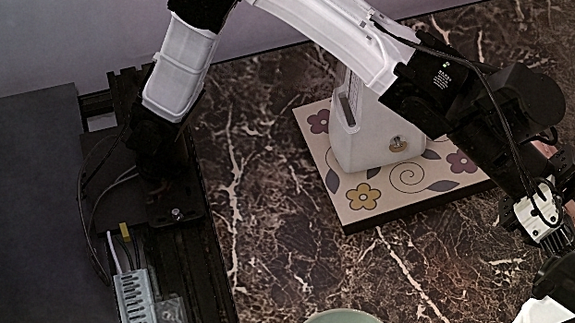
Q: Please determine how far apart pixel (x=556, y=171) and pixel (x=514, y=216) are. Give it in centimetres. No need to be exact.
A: 6
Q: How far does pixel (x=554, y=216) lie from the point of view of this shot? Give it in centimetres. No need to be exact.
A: 146
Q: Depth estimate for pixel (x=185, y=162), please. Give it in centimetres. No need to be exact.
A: 183
